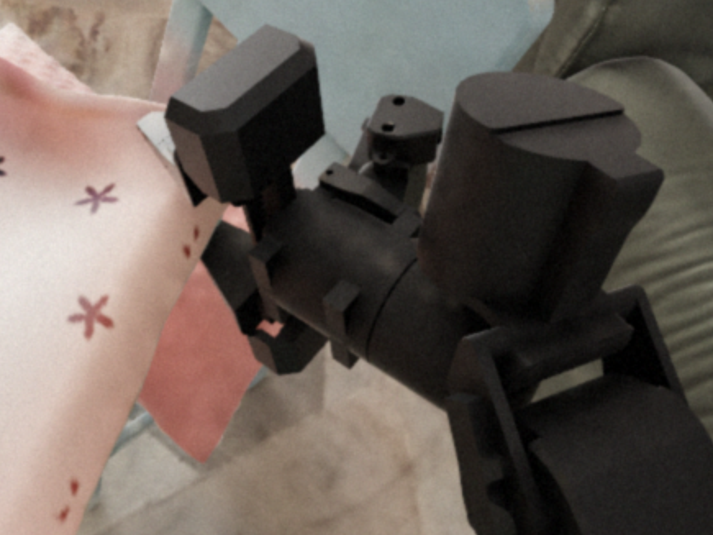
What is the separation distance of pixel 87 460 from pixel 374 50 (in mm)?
353

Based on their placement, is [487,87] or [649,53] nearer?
[487,87]

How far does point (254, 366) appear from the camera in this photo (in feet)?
1.737

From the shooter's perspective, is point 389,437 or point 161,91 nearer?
point 161,91

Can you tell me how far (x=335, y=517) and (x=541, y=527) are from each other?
0.707m

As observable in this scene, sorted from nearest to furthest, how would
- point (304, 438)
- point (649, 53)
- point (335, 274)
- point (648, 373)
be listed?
point (648, 373) → point (335, 274) → point (649, 53) → point (304, 438)

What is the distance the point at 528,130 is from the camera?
0.184 meters

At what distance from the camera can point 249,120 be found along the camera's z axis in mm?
213

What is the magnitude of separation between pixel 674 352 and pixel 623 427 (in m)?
0.535

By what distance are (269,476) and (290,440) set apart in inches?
2.32

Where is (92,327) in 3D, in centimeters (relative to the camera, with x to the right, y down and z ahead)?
(-11.8, 2.7, 26.9)

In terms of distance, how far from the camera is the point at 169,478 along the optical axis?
789mm

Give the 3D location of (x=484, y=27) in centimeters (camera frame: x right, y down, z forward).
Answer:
(8.3, -15.7, 41.8)

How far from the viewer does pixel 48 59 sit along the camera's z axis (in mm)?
619

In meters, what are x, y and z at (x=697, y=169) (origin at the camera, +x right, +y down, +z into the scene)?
(0.361, -0.103, 0.684)

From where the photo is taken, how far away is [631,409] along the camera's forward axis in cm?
20.1

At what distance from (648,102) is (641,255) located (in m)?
0.172

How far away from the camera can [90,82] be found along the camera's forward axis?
1073 mm

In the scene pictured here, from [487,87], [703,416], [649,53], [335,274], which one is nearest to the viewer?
[487,87]

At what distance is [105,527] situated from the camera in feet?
2.416

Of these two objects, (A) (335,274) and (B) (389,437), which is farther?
(B) (389,437)

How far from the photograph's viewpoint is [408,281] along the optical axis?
0.241m

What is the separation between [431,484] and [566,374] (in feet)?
0.812
